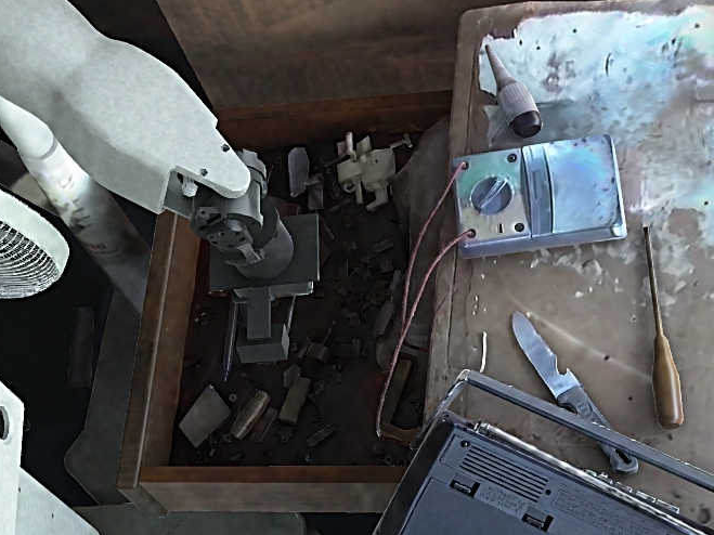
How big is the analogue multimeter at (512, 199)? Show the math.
Actual size ~ 14.7 cm
Edges: (454, 207), (620, 185)
Size in pixels = sqrt((620 - 454)**2 + (207 - 185)**2) = 167 px
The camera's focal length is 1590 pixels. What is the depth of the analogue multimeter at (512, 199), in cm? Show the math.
Distance from the camera = focal length * actual size / size in pixels = 1590 * 14.7 / 167 = 140.0 cm
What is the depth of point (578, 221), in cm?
138.7
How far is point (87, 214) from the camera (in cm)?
180.2
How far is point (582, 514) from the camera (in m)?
1.237
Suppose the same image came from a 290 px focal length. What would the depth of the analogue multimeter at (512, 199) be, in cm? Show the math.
Distance from the camera = focal length * actual size / size in pixels = 290 * 14.7 / 167 = 25.5 cm
